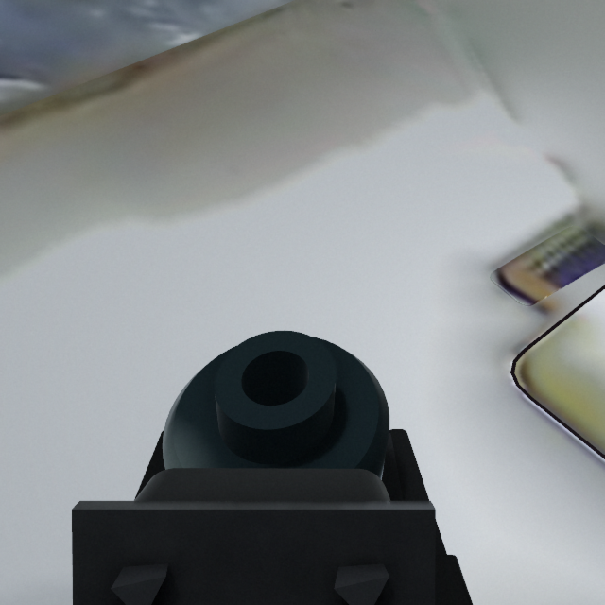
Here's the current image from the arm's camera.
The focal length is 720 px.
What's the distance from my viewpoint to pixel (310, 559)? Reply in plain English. Pixel (310, 559) sits about 0.053 meters away.
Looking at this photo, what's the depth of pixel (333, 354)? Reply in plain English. It's 0.122 meters away.
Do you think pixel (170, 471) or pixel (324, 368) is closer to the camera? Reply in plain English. Pixel (170, 471) is closest.
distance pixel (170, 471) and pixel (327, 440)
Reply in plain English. 0.045 meters
